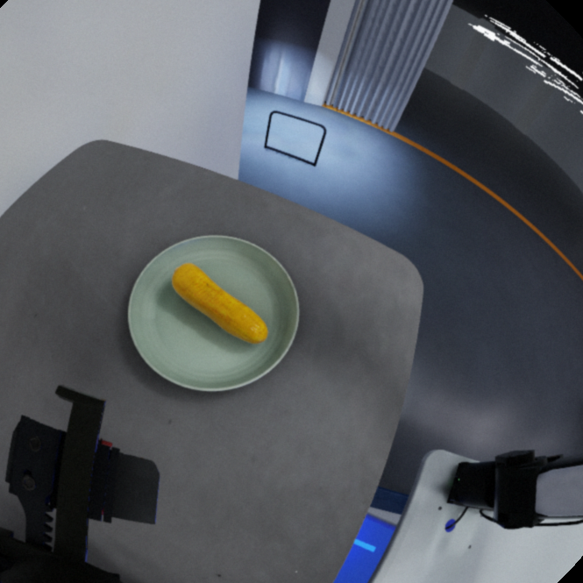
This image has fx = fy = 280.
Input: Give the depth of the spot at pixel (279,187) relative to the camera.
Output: That's 63 inches.
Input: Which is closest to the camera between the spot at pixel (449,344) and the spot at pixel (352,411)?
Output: The spot at pixel (352,411) is nearer.
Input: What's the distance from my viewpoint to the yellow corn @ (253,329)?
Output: Close to 11 inches.
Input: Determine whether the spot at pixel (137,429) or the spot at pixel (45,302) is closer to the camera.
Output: It looks like the spot at pixel (137,429) is nearer.
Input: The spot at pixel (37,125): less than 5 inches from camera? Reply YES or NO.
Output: NO
